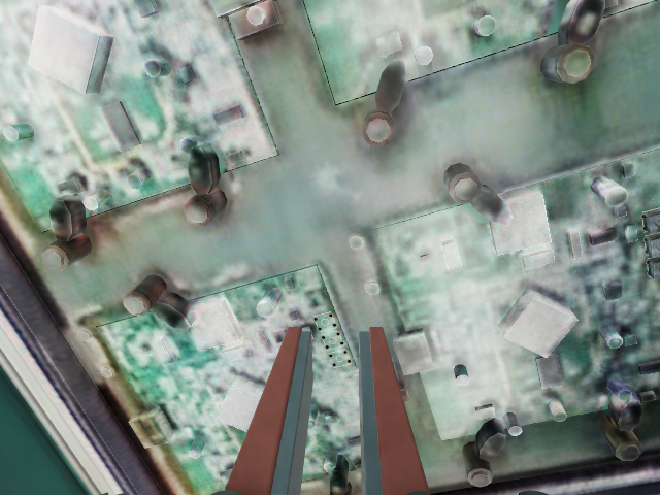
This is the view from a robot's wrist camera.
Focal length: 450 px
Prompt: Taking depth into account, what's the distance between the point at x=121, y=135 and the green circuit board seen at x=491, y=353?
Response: Approx. 0.154 meters.

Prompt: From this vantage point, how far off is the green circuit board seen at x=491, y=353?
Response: Approx. 0.172 meters.

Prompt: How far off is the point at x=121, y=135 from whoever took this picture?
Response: Approx. 0.155 meters.

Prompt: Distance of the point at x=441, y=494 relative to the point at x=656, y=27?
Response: Approx. 0.194 meters.

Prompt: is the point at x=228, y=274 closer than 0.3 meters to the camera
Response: Yep.

